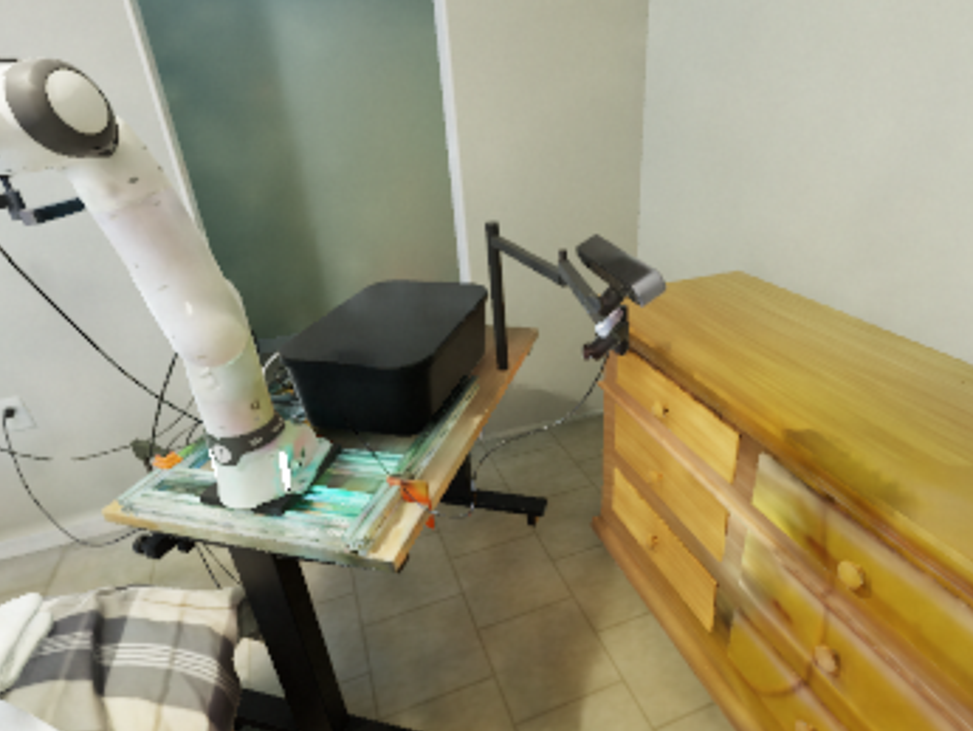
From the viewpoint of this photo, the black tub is 4 ft away.
